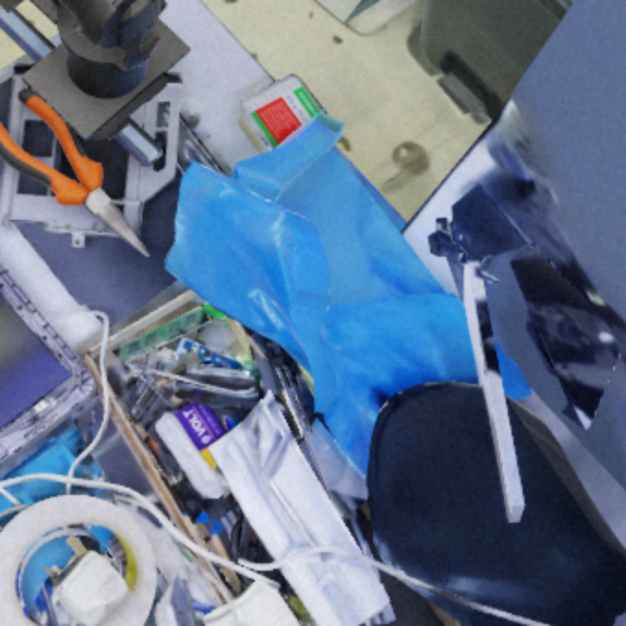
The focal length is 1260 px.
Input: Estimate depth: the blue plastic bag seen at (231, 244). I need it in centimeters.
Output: 86.9 centimetres
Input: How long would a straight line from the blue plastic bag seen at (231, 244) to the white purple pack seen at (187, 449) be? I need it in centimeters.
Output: 16.3 centimetres
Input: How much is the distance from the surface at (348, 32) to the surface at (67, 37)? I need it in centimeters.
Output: 122.0 centimetres
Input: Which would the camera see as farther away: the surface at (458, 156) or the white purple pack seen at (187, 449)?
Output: the surface at (458, 156)
